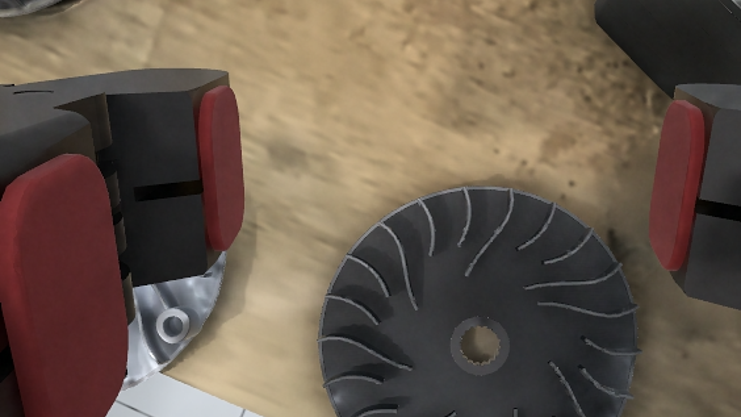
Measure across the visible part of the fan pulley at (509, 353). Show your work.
Actual size: about 12.3 cm
Edge pixels: (320, 315), (631, 379)
Size in the image = sqrt((631 - 320)^2 + (379 - 315)^2) = 318 px
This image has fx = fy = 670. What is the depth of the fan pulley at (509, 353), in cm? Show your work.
Depth = focal length * actual size / size in the image = 670 * 12.3 / 318 = 25.9 cm
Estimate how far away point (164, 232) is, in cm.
13.3
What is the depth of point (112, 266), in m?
0.091
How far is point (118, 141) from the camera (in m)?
0.124
